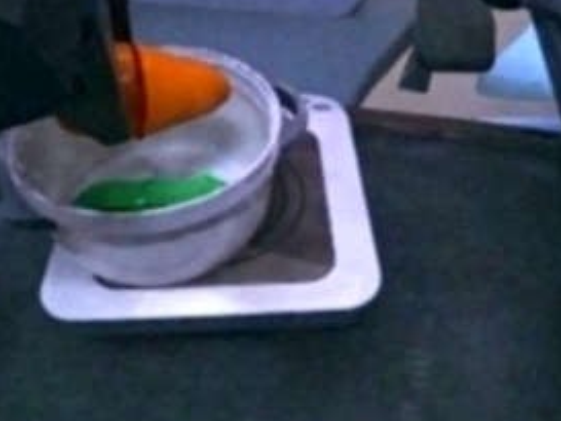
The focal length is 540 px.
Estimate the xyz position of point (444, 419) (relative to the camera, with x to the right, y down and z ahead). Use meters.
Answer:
(0.073, 0.093, 0.239)

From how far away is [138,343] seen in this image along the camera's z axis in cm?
26.5

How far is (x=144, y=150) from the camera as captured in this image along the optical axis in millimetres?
304

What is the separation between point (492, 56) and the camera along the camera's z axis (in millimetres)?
597

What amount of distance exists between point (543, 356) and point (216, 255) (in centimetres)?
16.5

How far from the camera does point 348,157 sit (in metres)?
0.307

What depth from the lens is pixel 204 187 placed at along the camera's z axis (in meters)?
0.249

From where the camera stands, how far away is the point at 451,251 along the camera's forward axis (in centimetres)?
30.5

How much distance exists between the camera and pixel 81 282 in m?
0.247

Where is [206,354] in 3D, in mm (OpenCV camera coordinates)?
(-35, 69, 261)

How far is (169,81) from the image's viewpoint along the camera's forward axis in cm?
22.0

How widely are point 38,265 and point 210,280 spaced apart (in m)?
0.111

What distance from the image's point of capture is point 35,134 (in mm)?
249

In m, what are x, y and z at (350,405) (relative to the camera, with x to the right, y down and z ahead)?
(0.032, 0.088, 0.244)
